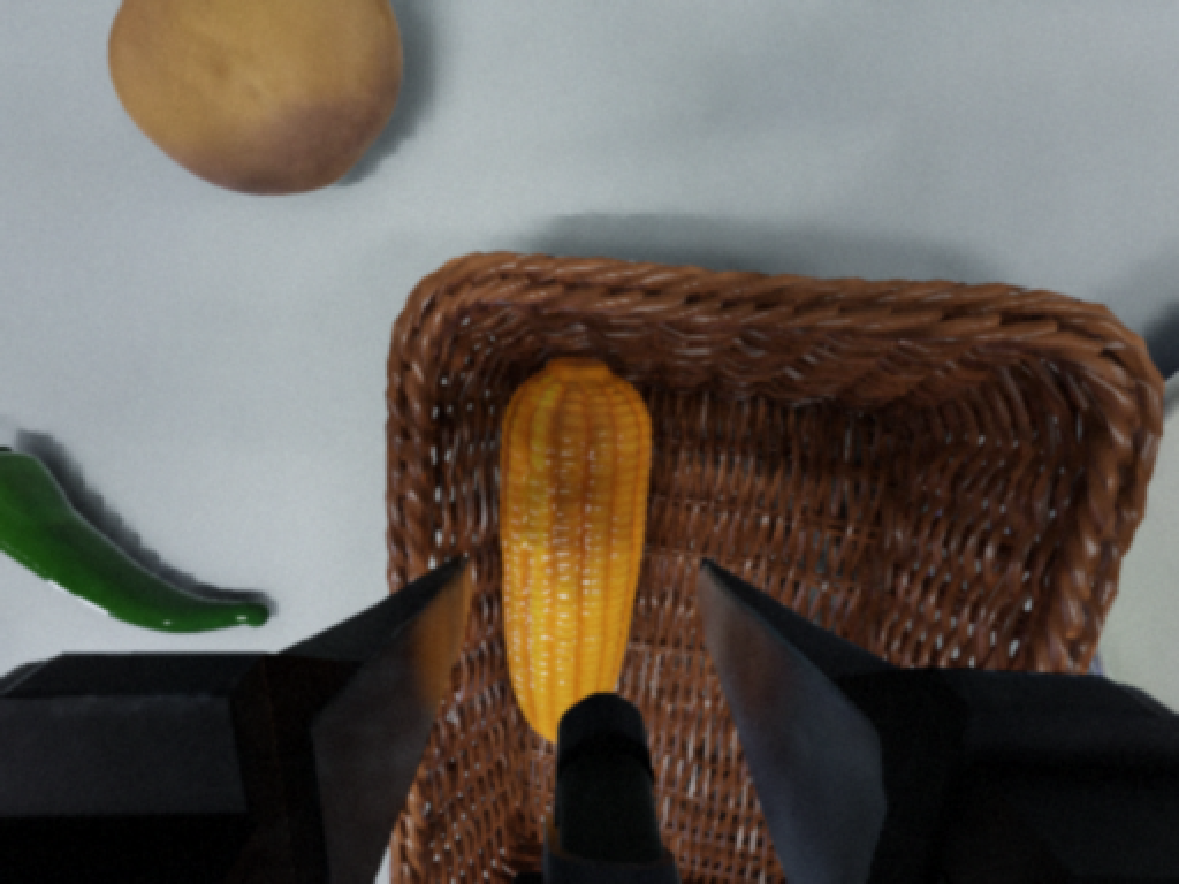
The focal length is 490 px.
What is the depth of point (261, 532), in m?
0.237
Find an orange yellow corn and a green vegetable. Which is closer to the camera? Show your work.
Orange yellow corn: at (574, 452), depth ≈ 13.5 cm
Green vegetable: at (81, 560), depth ≈ 23.0 cm
Comparison: 13.5 < 23.0
Answer: orange yellow corn
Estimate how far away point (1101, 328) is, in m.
0.108
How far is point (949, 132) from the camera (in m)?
0.160
